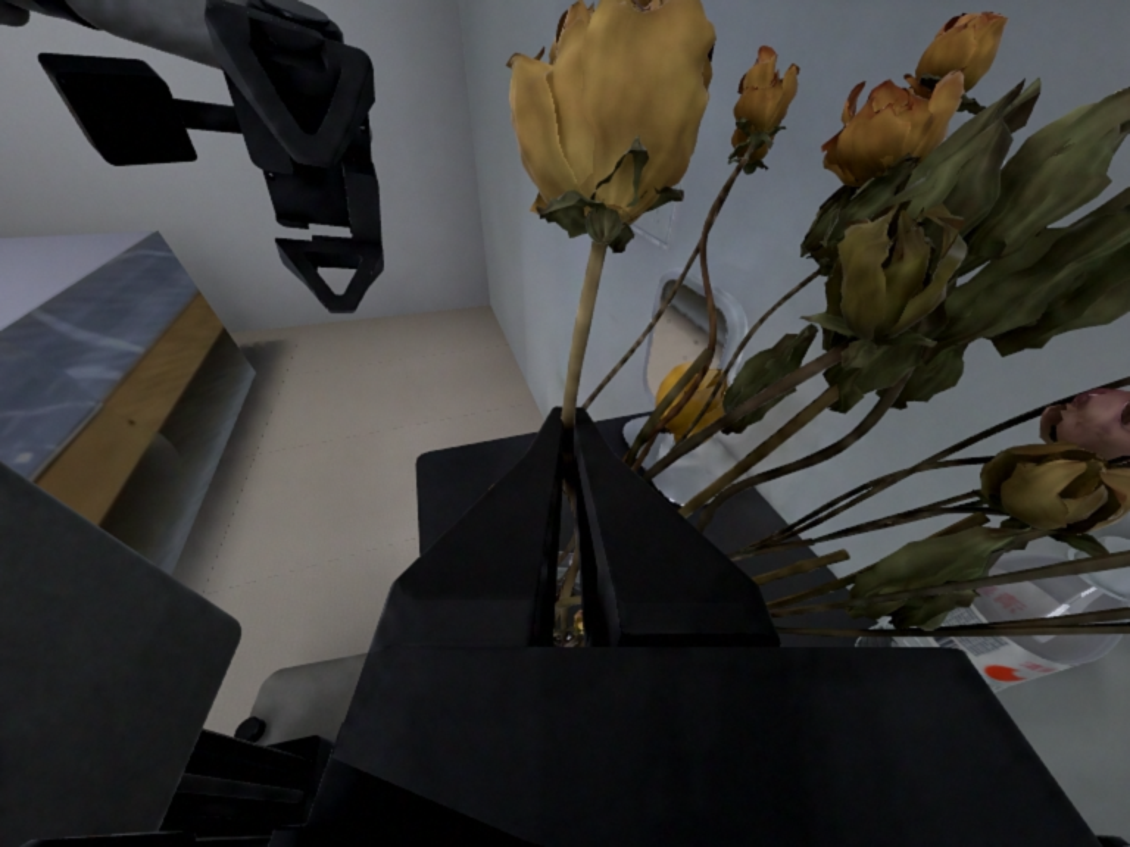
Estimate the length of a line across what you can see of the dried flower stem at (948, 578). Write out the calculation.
Actual span ≈ 2.4 cm
Endpoints: (948, 526), (948, 636)
Apparent span = 636 - 526 = 110 px
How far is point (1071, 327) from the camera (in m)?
0.07
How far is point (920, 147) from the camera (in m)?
0.08
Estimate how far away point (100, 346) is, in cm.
107.5
